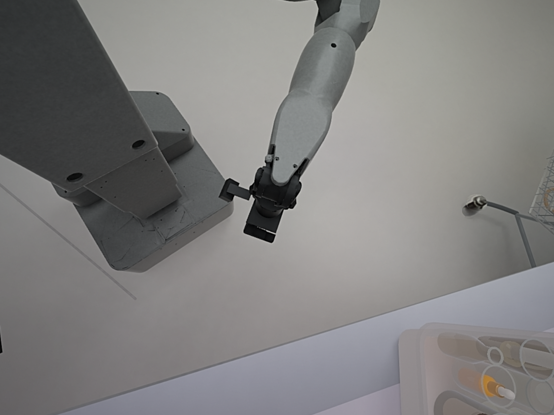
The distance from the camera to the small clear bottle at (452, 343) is 45 centimetres.
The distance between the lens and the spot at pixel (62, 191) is 87 centimetres.
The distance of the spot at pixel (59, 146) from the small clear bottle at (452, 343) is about 68 centimetres.
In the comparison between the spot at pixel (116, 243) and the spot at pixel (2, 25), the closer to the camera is the spot at pixel (2, 25).
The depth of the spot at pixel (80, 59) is 31 centimetres.
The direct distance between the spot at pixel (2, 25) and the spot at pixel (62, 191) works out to 77 centimetres.
